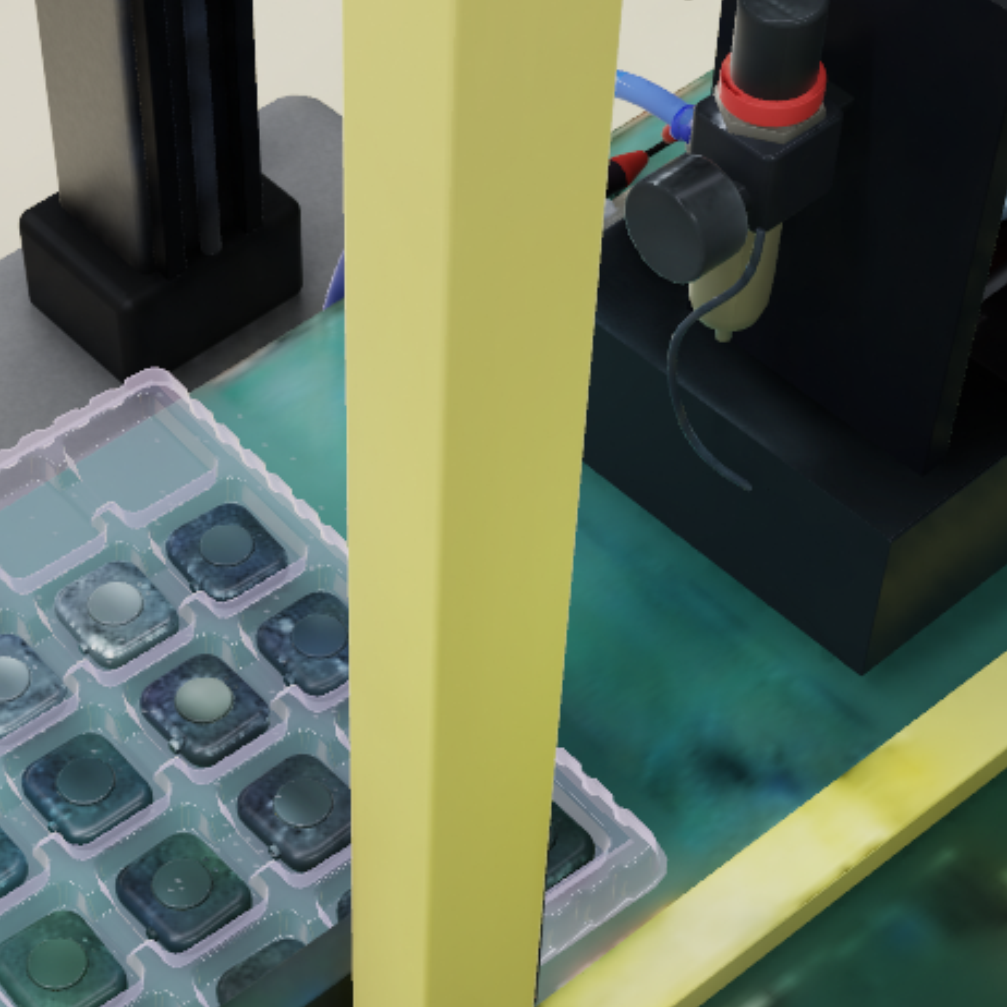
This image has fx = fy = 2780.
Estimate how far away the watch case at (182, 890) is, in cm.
103.3
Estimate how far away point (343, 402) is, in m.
1.179
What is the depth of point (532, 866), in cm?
80.7
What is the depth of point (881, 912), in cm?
103.1
